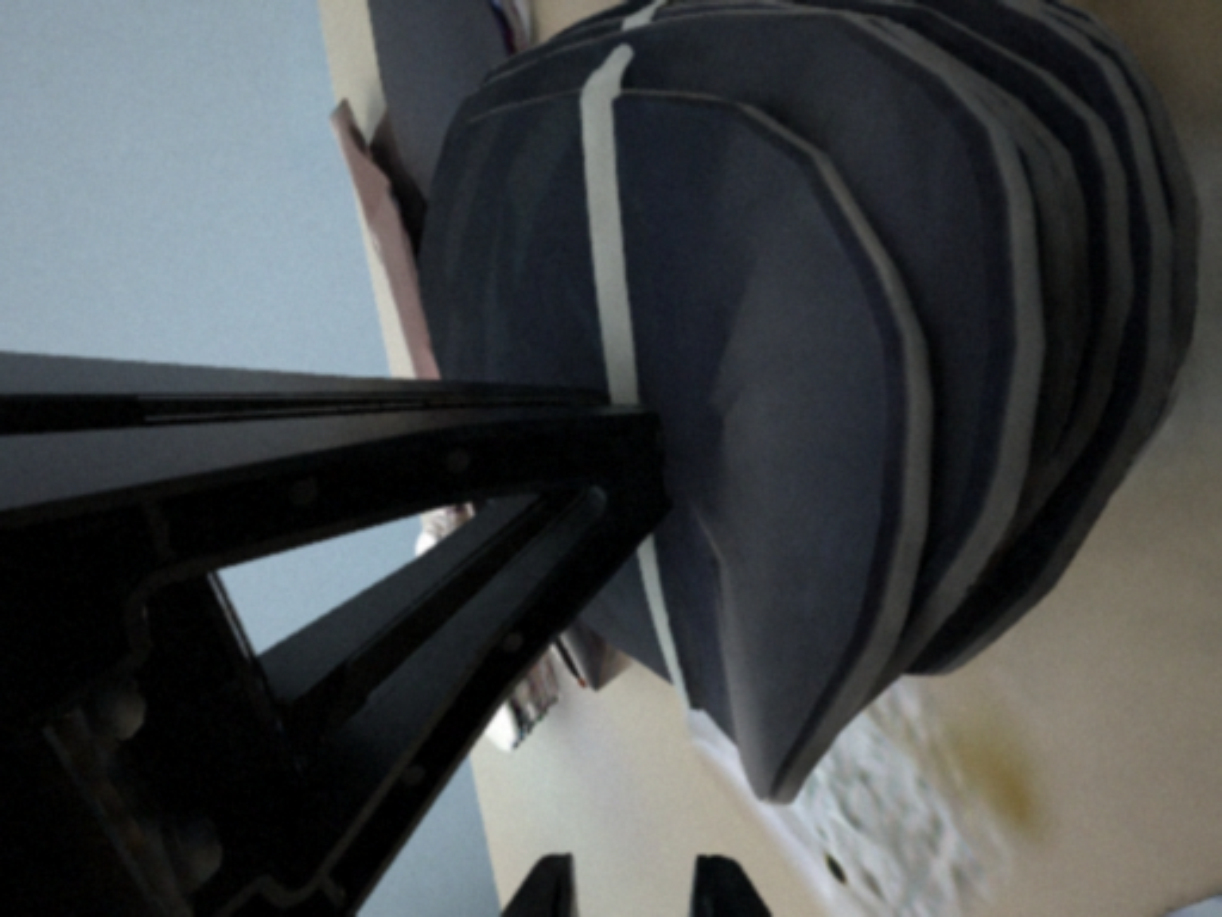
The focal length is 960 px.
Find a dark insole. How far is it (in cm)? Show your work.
Position in the image: (774, 438)
Endpoints: (755, 108), (822, 756)
Span in the image = √((822 - 755)² + (756 - 108)²) = 651 px
Real span ≈ 5.9 cm
Distance = focal length · real span / span in the image = 960 · 5.9 / 651 = 8.7 cm
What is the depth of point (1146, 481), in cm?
12.8
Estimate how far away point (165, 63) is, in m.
1.198
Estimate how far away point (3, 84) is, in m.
1.124
